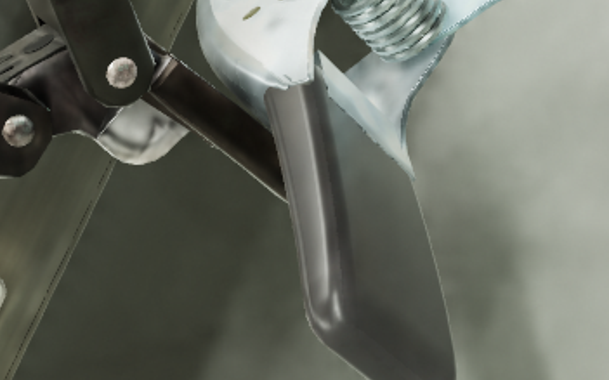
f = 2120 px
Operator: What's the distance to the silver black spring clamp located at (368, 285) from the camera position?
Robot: about 295 mm
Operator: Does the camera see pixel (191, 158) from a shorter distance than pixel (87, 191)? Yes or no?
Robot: no
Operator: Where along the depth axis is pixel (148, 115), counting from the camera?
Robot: about 350 mm
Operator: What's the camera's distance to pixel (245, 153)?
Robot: about 354 mm
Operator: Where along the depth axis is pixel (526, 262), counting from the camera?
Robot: about 444 mm
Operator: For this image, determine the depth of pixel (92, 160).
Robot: about 422 mm
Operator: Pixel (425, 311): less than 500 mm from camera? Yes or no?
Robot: yes
